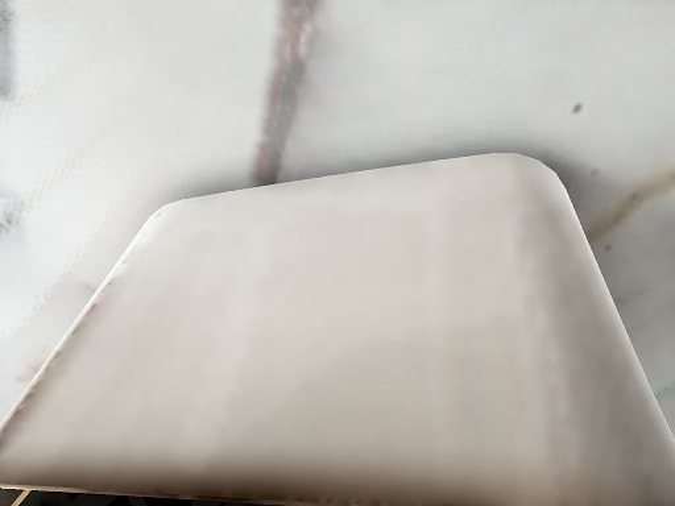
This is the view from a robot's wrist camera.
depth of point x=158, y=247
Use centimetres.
11.7 centimetres
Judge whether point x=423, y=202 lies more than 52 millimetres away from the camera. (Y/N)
Y
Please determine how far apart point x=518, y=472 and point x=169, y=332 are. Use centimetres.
5.9 centimetres
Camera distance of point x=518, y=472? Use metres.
0.063 metres
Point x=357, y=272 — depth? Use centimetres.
9.7 centimetres
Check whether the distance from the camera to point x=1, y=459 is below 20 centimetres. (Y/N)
Y
